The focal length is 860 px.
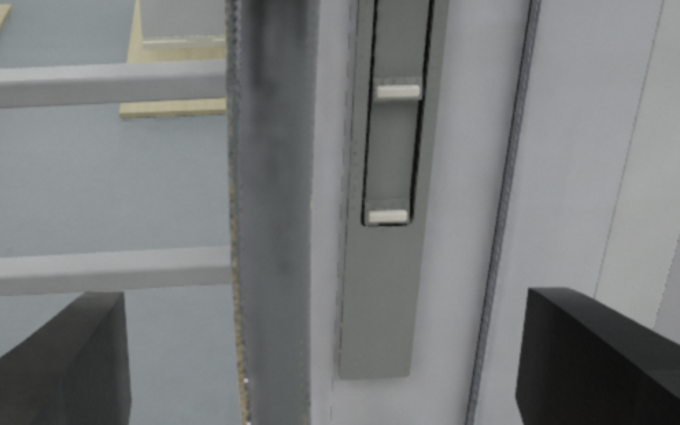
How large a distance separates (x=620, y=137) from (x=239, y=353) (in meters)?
0.139

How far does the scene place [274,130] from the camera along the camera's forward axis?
19.9cm

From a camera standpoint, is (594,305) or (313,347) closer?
(594,305)

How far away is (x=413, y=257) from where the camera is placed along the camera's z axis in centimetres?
29.5

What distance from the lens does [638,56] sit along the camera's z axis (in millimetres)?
266

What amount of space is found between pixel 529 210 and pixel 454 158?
1.24 inches

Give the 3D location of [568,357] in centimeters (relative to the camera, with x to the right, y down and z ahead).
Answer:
(3.1, 2.0, 12.1)

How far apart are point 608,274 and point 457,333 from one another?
0.184 feet

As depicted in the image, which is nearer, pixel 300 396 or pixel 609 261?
pixel 300 396

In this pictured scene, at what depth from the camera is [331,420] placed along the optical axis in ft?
1.085

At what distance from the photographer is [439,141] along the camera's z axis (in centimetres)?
27.7

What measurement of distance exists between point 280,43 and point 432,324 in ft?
0.506

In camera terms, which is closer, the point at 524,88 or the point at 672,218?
the point at 524,88

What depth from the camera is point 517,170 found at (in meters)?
0.280

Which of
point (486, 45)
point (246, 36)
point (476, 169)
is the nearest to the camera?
point (246, 36)

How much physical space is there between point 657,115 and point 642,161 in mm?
16

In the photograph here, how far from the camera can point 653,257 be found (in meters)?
0.306

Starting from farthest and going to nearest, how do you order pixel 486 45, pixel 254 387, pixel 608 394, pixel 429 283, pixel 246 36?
pixel 429 283, pixel 486 45, pixel 254 387, pixel 246 36, pixel 608 394

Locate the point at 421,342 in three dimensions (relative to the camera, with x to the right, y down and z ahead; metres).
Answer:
(0.030, 0.047, 0.317)

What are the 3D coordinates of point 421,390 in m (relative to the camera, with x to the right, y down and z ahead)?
(0.031, 0.067, 0.329)

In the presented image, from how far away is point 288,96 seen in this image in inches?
7.70

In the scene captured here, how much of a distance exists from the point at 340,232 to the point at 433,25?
0.248 feet

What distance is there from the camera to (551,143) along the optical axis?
10.89 inches
